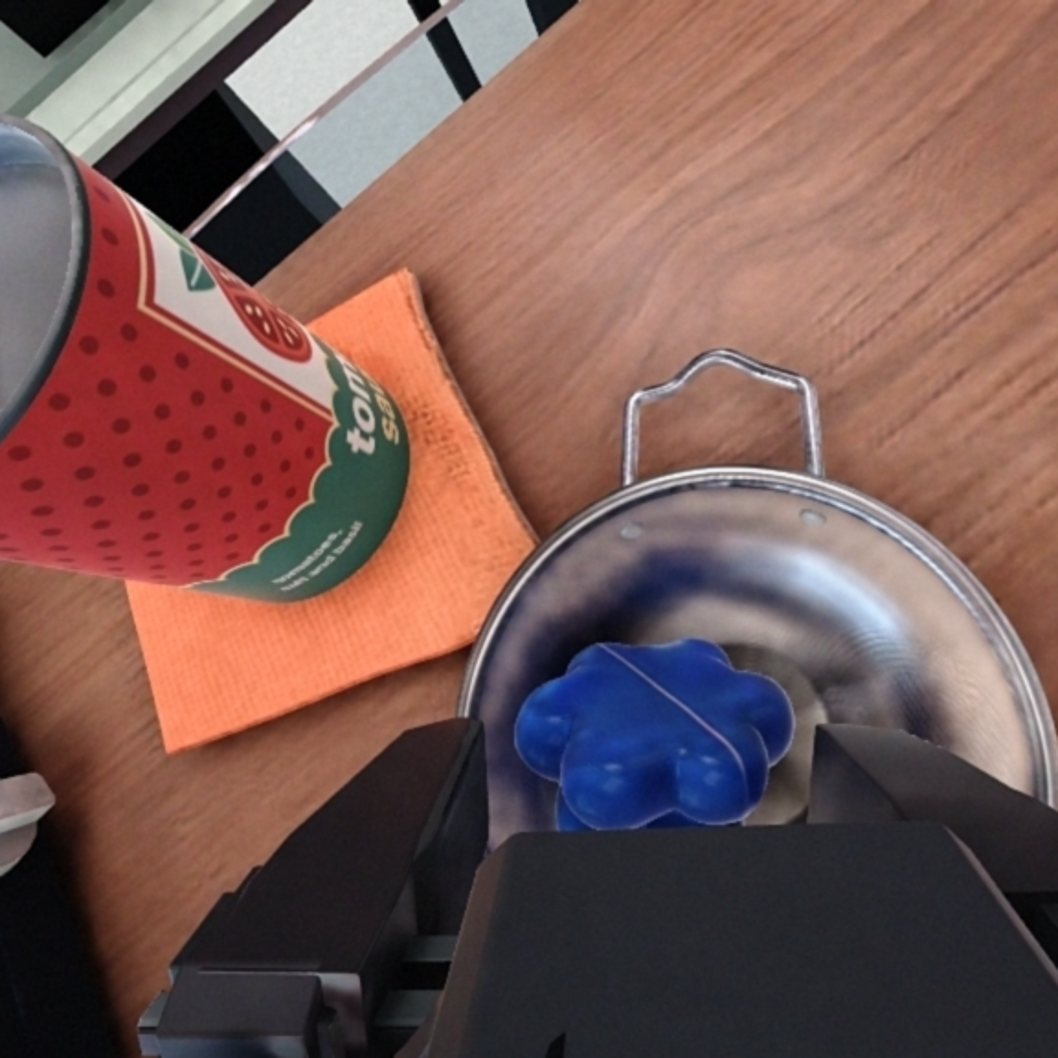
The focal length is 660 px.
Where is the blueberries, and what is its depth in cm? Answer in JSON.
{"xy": [652, 730], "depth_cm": 10.2}
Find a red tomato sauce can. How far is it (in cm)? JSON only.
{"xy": [72, 393], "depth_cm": 8.7}
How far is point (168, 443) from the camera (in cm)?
10.2
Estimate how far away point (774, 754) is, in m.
0.11
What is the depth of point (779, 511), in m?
0.12
